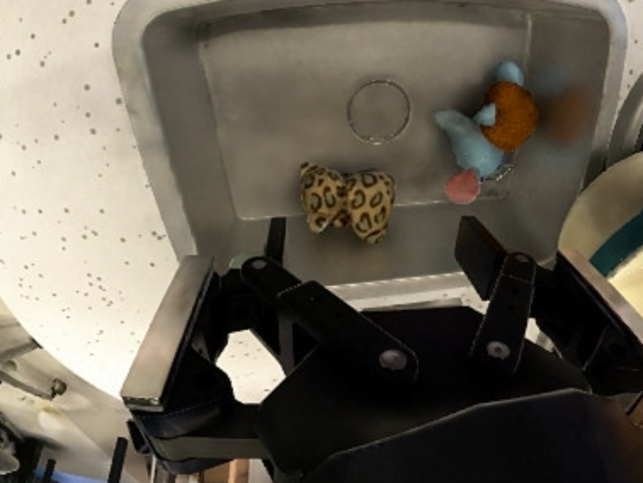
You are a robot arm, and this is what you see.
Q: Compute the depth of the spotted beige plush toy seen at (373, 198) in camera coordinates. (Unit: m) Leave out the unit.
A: 0.226
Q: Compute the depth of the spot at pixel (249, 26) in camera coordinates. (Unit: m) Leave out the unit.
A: 0.192
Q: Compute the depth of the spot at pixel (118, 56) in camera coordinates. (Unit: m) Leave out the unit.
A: 0.135
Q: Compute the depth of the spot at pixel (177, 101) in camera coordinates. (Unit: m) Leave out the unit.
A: 0.174
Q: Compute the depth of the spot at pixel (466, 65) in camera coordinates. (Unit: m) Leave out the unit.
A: 0.211
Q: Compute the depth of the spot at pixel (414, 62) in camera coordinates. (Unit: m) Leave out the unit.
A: 0.211
